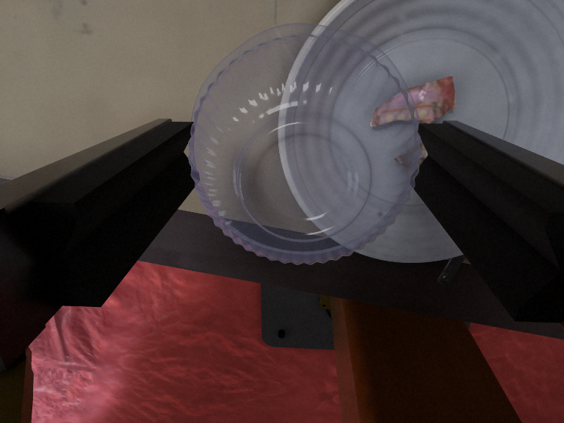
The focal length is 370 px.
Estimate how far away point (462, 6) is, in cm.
14.1
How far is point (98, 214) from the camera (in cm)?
6.7
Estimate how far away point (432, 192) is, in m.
0.103
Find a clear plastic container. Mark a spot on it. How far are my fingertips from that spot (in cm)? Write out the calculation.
Where the fingertips would meet: at (304, 146), depth ≈ 12.8 cm
Clear plastic container: at (348, 172), depth ≈ 10.1 cm
Forward = object depth - fingertip depth = 10.1 - 12.8 = -2.7 cm
Right of the fingertips ≈ 1.1 cm
Down from the fingertips ≈ 1.2 cm
Straight-line distance = sqrt(forward^2 + right^2 + down^2) = sqrt((-2.7)^2 + 1.1^2 + 1.2^2) = 3.2 cm
